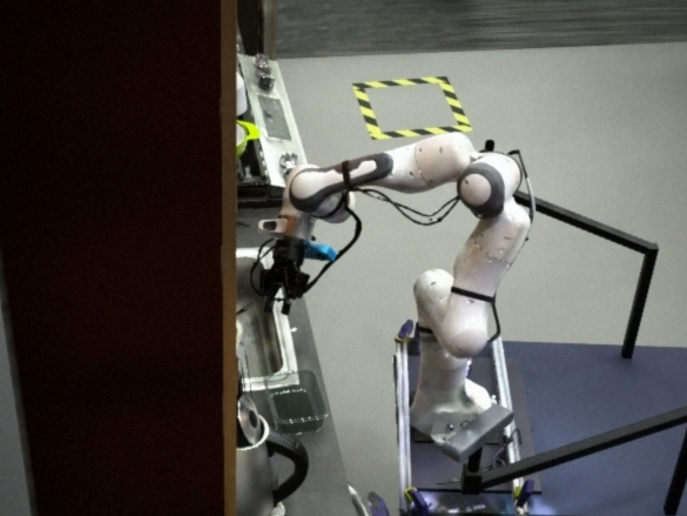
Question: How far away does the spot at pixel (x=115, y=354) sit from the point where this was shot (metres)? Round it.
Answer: That's 1.8 metres.

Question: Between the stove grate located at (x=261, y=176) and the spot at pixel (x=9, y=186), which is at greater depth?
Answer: The stove grate located at (x=261, y=176) is the more distant one.

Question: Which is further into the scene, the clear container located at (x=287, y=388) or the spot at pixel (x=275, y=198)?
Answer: It would be the spot at pixel (x=275, y=198).

